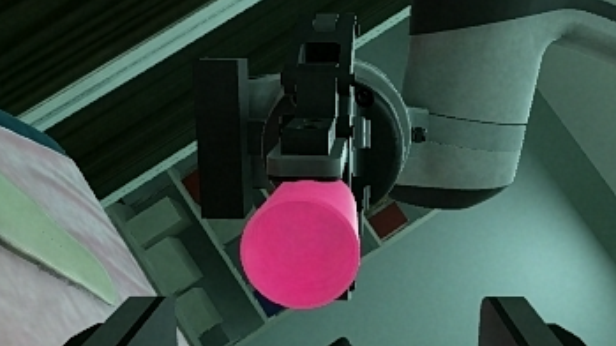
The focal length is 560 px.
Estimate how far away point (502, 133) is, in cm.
38.4
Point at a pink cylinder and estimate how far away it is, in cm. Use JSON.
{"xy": [293, 240], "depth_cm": 18.3}
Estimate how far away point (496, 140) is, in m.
0.38
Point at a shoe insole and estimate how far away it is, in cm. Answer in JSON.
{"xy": [9, 218], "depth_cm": 55.7}
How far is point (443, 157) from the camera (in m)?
0.39
